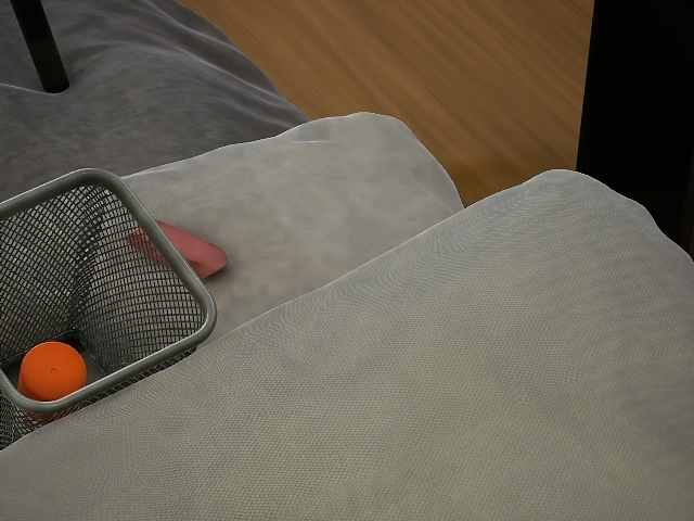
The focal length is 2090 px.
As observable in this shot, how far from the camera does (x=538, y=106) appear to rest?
2546 mm

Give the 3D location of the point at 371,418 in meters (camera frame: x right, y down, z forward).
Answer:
(0.009, 0.060, 0.795)

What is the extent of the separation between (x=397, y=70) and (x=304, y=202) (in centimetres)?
153.3

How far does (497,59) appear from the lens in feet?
8.654

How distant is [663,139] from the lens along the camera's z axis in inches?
62.03

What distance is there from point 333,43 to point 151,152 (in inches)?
48.63

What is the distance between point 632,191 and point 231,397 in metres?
0.857

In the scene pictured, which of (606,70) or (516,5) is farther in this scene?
(516,5)

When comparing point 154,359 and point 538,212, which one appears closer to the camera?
point 154,359

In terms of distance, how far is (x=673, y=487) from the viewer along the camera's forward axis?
0.787 metres

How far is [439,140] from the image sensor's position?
247.3cm

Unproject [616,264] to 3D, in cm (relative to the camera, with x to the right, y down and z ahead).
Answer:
(11.4, 0.2, 88.7)

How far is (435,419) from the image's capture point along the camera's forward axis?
31.31 inches

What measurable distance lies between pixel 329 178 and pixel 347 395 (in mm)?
318

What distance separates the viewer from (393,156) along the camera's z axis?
45.63 inches

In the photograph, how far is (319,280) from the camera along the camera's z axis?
103.9cm

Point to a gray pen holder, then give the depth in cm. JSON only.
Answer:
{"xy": [86, 176], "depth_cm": 90.0}

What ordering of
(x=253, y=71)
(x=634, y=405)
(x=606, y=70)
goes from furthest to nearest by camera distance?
(x=253, y=71), (x=606, y=70), (x=634, y=405)
